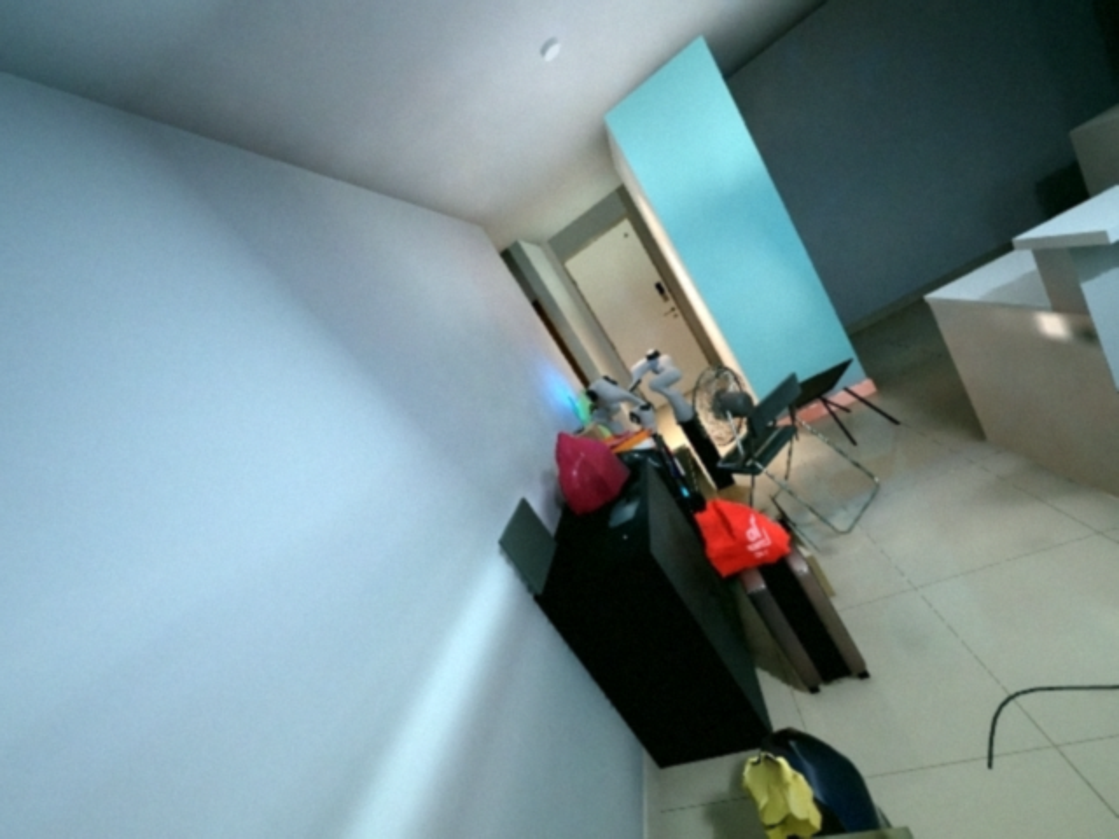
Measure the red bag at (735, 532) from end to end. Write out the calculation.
Real span ≈ 27.8 cm
Opposite edges: (704, 542), (772, 522)
Apparent span = √((772 − 704)² + (542 − 522)²) = 71 px
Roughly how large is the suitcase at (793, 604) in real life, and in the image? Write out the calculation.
Real span ≈ 49.4 cm
Opposite edges: (767, 562), (838, 677)
Apparent span = √((838 − 767)² + (677 − 562)²) = 135 px
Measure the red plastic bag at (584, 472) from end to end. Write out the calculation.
Real span ≈ 36.5 cm
Opposite edges: (556, 441), (610, 501)
Apparent span = √((610 − 556)² + (501 − 441)²) = 81 px
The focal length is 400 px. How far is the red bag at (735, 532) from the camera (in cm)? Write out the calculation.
Depth = focal length × real span / apparent span = 400 × 27.8 / 71 = 156.6 cm
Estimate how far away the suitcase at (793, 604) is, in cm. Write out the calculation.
Depth = focal length × real span / apparent span = 400 × 49.4 / 135 = 146.4 cm
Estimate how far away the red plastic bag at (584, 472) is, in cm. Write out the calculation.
Depth = focal length × real span / apparent span = 400 × 36.5 / 81 = 180.2 cm
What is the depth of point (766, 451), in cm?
230.0
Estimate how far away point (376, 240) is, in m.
1.784
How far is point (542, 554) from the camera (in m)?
1.572
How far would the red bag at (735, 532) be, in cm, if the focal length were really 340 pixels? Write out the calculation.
Depth = focal length × real span / apparent span = 340 × 27.8 / 71 = 133.1 cm
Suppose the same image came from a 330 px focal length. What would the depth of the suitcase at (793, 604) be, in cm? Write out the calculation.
Depth = focal length × real span / apparent span = 330 × 49.4 / 135 = 120.8 cm
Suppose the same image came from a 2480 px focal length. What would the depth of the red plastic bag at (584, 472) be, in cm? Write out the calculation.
Depth = focal length × real span / apparent span = 2480 × 36.5 / 81 = 1117.5 cm
